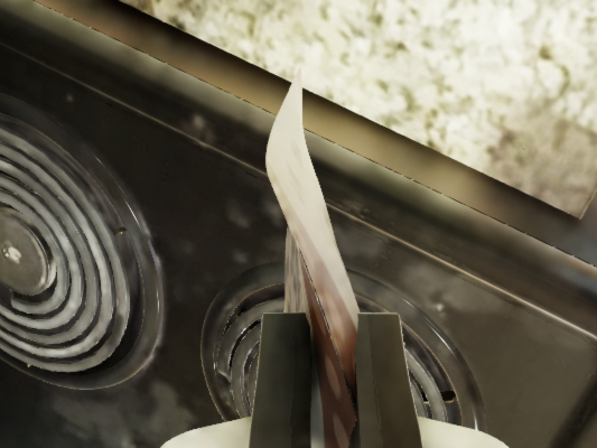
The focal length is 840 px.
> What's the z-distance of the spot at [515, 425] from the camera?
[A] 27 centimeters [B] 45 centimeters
B
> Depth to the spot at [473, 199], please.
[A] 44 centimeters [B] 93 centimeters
A
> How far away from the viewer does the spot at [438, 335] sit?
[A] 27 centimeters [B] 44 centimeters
B
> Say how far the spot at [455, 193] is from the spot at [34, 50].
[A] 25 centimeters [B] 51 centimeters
A
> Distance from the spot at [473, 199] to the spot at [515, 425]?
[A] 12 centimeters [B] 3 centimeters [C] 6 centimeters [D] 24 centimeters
A
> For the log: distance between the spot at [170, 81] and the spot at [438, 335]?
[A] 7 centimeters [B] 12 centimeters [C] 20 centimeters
C
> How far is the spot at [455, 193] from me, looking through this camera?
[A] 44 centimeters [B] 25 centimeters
A
